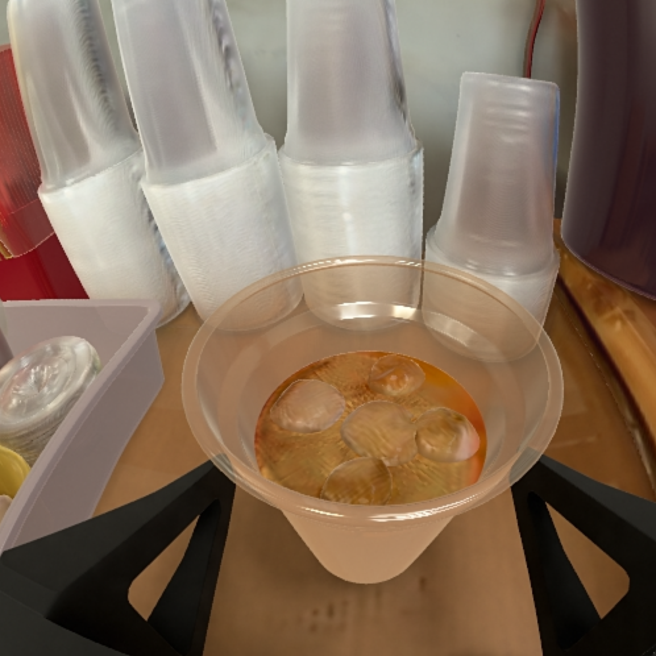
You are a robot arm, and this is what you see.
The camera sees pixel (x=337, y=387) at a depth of 0.116 m.
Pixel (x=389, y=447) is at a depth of 0.093 m.
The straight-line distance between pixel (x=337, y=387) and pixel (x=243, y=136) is 0.156 m.
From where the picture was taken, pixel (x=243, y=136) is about 0.189 m away.
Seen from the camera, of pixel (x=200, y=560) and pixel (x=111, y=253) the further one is pixel (x=111, y=253).
